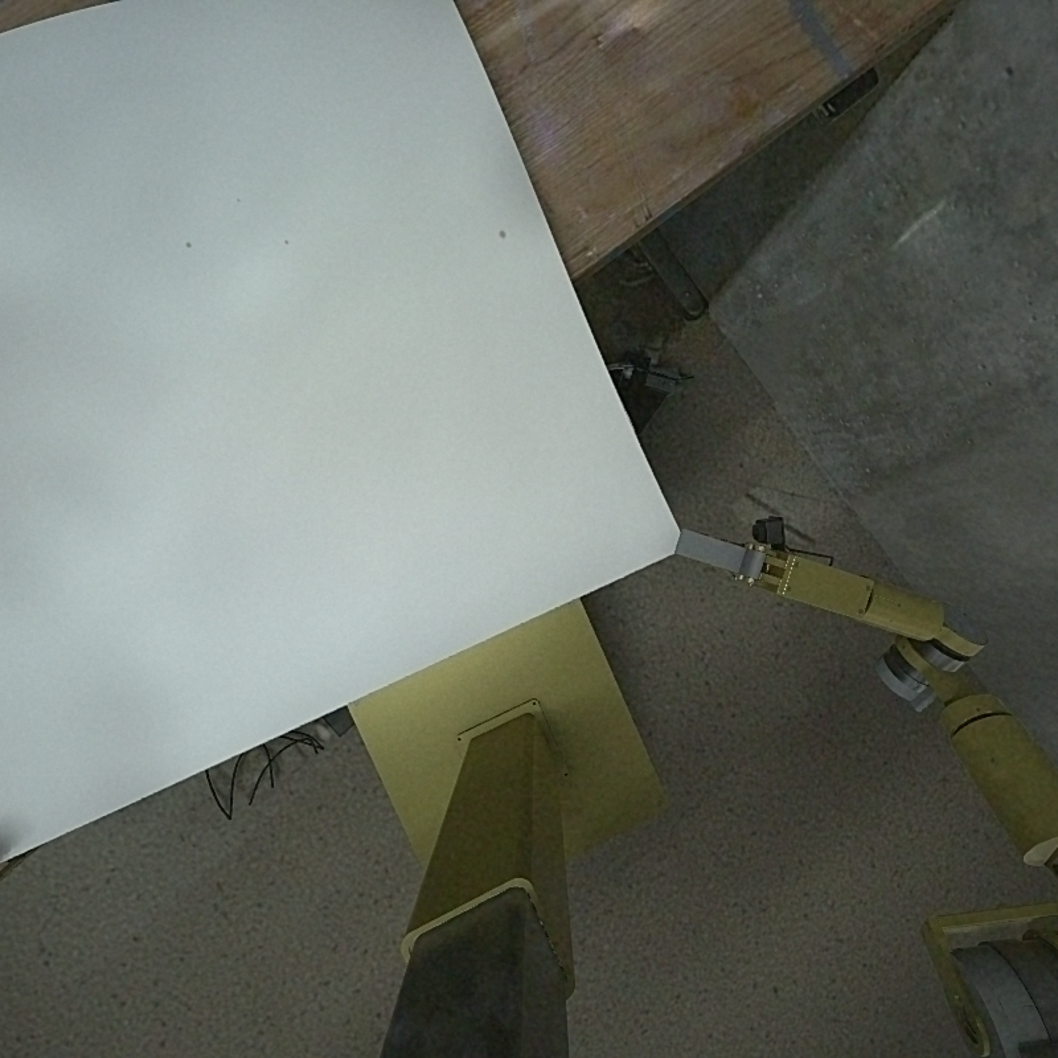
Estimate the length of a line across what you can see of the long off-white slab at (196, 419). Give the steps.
Real size ≈ 60.9 cm
Opposite edges: (21, 26), (327, 713)
Size in pixels = √((327 - 21)² + (713 - 26)²) = 752 px
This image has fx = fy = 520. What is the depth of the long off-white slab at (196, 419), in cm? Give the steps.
Depth = focal length · real size / size in pixels = 520 · 60.9 / 752 = 42.1 cm
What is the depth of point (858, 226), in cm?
87.1
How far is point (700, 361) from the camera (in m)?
1.412
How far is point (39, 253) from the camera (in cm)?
41.8
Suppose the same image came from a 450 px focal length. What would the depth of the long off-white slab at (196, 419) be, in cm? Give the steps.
Depth = focal length · real size / size in pixels = 450 · 60.9 / 752 = 36.4 cm
